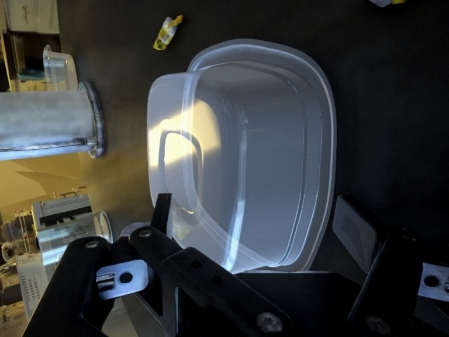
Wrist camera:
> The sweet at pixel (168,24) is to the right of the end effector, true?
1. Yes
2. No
2.
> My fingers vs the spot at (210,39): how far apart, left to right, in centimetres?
left 2.0cm
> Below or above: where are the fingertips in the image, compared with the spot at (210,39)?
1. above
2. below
2.
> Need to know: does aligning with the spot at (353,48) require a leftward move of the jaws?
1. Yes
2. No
2.
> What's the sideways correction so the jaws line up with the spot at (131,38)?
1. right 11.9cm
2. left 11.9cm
2.
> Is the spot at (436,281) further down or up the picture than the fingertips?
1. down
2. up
1.
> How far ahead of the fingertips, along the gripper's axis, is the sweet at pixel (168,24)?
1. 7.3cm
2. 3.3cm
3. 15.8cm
3.
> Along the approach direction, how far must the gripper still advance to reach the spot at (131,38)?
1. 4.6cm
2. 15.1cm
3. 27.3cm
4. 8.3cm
3.
